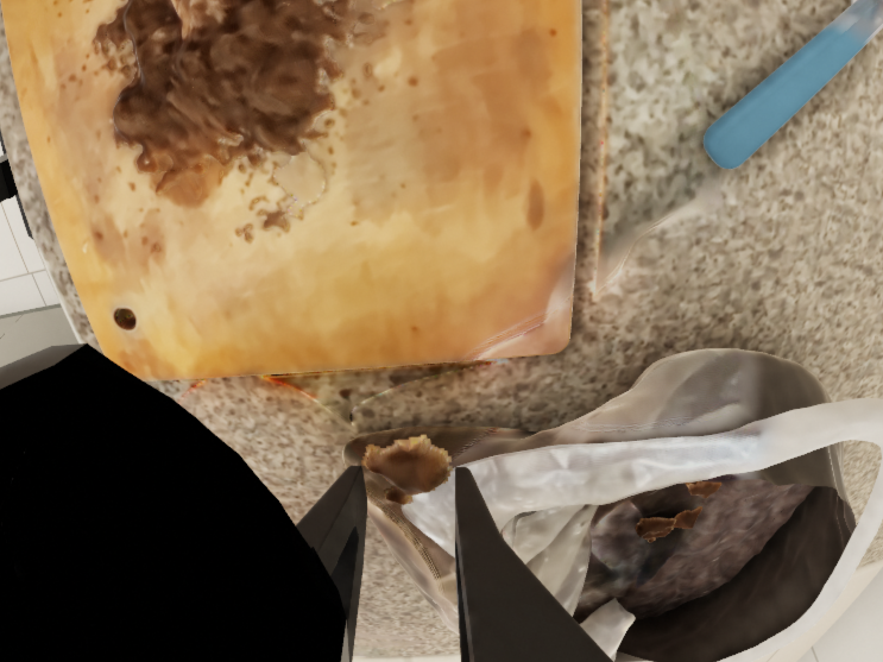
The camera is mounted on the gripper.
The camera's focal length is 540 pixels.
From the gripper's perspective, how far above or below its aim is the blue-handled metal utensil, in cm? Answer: 11.8 cm up
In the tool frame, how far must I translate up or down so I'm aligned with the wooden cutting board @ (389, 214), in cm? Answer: 3.8 cm up
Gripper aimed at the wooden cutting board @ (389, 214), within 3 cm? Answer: nope
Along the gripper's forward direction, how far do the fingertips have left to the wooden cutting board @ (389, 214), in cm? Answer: 9.2 cm
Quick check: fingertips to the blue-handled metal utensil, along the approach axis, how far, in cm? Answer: 8.9 cm
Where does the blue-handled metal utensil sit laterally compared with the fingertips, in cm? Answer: 15.4 cm to the right
